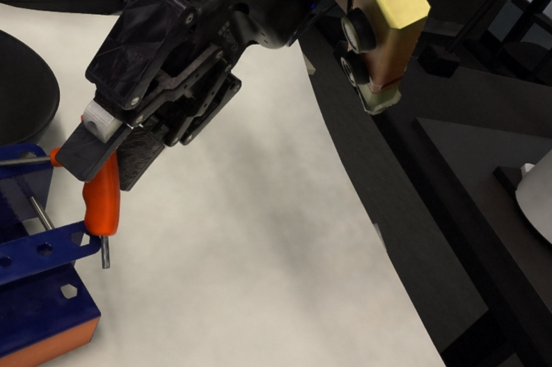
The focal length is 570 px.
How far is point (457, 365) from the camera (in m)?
1.01
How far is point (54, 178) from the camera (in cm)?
45.9
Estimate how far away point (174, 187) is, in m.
0.51
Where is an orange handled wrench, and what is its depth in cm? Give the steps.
Position in the image: (107, 208)
Edge pixels: (85, 211), (119, 208)
Apparent span = √((119 − 85)² + (211 − 208)²) = 34 px
Physical span ≈ 1.9 cm
Depth = focal length × physical span ÷ apparent span = 570 × 1.9 ÷ 34 = 31.9 cm
